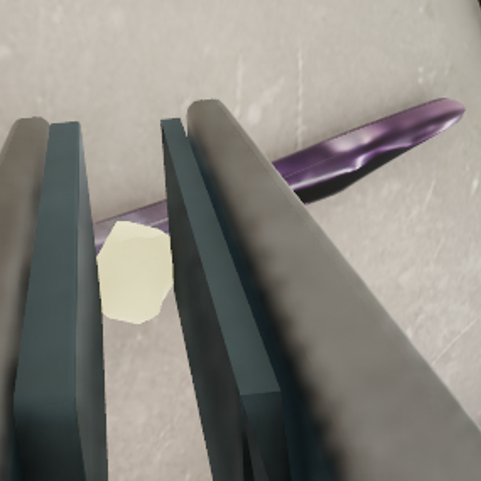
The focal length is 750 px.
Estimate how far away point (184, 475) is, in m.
0.169
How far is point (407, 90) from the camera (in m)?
0.173
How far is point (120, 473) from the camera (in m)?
0.161
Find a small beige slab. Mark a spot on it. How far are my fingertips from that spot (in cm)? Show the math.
Where the fingertips would meet: at (127, 209), depth ≈ 8.0 cm
Small beige slab: at (144, 259), depth ≈ 8.0 cm
Forward = object depth − fingertip depth = 8.0 − 8.0 = 0.0 cm
Right of the fingertips ≈ 0.2 cm
Down from the fingertips ≈ 0.5 cm
Straight-line distance = √(forward² + right² + down²) = √(0.0² + 0.2² + 0.5²) = 0.5 cm
